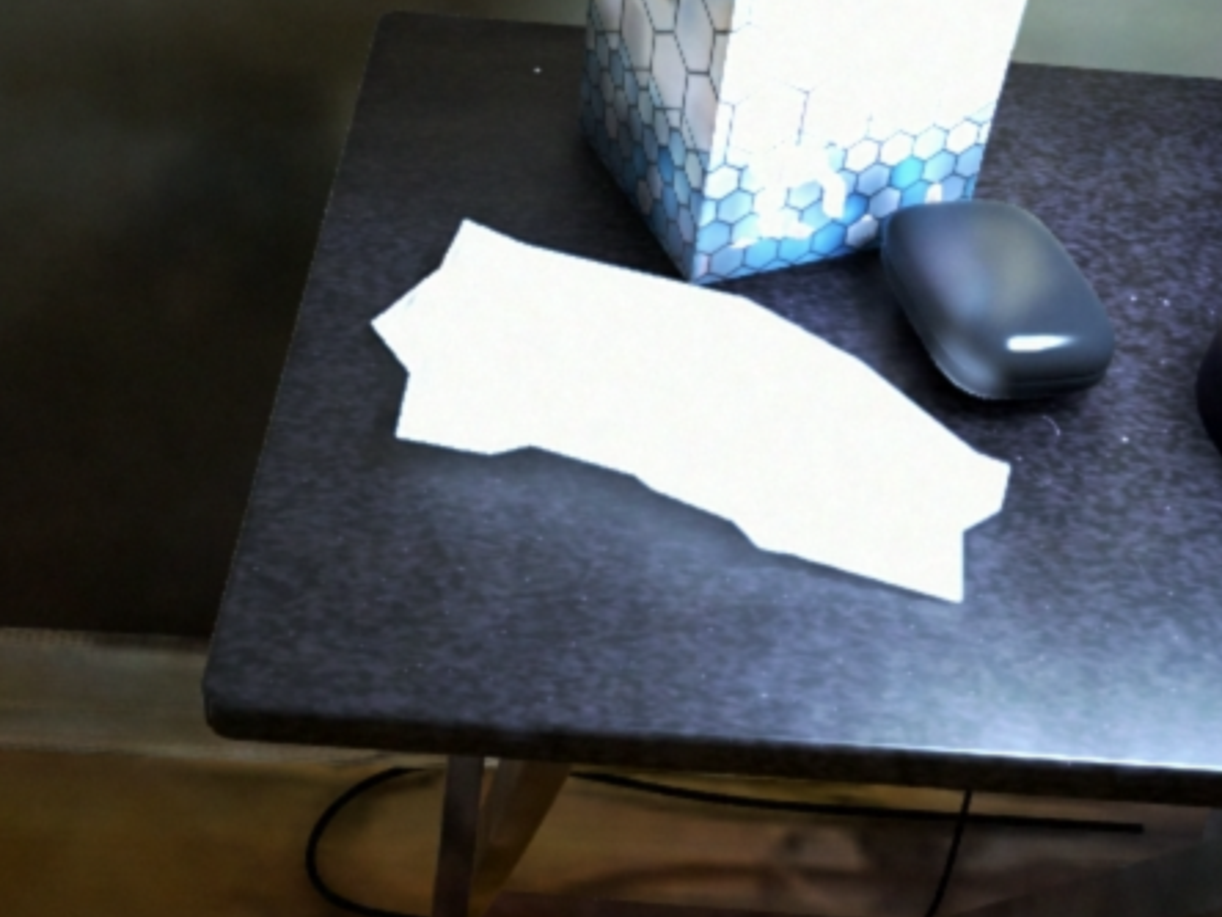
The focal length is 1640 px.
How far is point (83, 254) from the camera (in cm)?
91.8
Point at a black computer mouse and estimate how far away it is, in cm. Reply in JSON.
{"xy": [1036, 329], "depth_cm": 52.0}
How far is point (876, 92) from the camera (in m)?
0.546
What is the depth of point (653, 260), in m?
0.583
